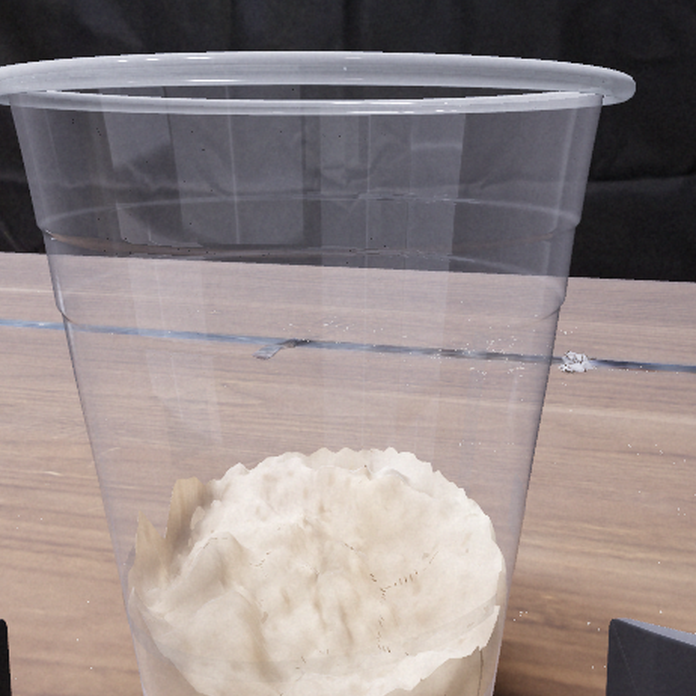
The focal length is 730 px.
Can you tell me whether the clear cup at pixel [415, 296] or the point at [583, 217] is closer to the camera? clear cup at pixel [415, 296]
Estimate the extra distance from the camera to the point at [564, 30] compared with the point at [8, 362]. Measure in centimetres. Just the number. 20
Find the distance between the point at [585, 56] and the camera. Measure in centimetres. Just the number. 61
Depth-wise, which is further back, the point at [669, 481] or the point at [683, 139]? point at [683, 139]
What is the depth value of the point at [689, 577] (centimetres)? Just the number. 20
